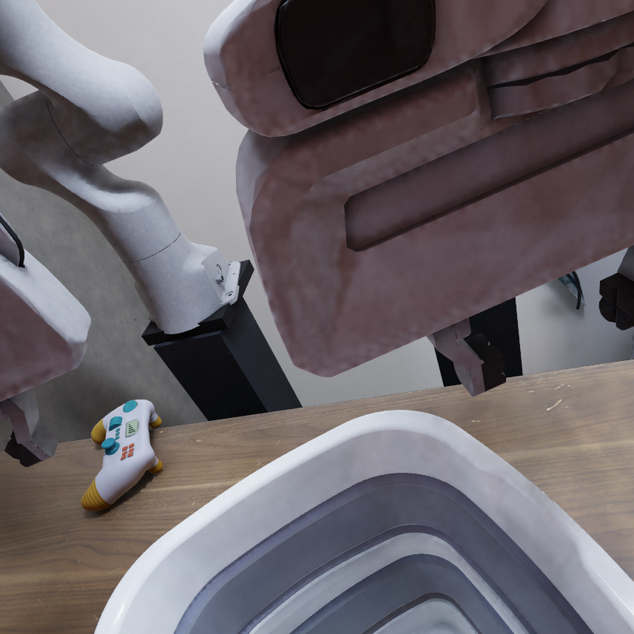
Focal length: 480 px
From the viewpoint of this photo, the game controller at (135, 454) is 592mm away.
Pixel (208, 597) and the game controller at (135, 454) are 351mm apart.
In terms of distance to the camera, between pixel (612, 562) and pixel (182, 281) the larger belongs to pixel (182, 281).
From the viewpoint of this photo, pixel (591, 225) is 149mm away.
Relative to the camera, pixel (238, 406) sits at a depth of 974mm.
